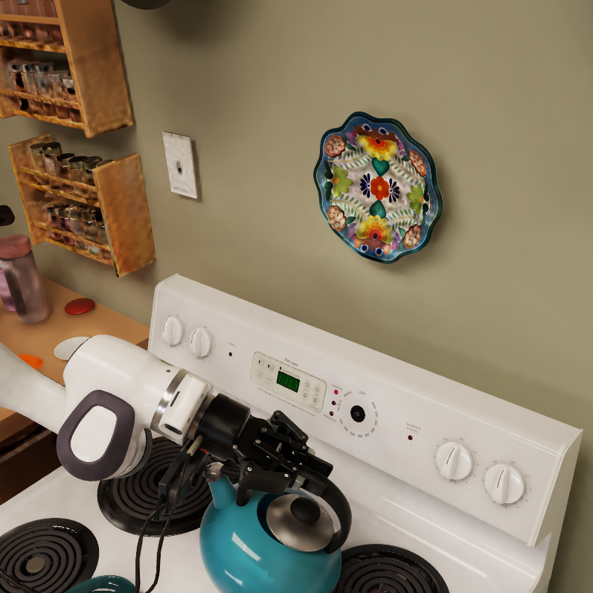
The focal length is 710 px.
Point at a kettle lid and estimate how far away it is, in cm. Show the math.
Location: (303, 529)
Edges: (267, 506), (331, 538)
Size in the image = √((331 - 267)² + (538 - 506)²) = 72 px
True size ≈ 9.4 cm
Distance = focal length · true size / size in the image = 710 · 9.4 / 72 = 92.7 cm
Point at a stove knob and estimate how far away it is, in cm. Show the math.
Location: (449, 458)
Edges: (454, 441), (454, 478)
Size in the image = 478 - 441 = 37 px
True size ≈ 5.0 cm
Distance = focal length · true size / size in the image = 710 · 5.0 / 37 = 95.9 cm
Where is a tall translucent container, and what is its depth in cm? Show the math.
Location: (17, 269)
Edges: (10, 235), (35, 323)
Size in the image = √((35 - 10)² + (323 - 235)²) = 91 px
True size ≈ 21.6 cm
Distance = focal length · true size / size in the image = 710 · 21.6 / 91 = 168.5 cm
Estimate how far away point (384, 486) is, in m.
1.13
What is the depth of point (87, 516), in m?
1.16
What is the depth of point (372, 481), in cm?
114.8
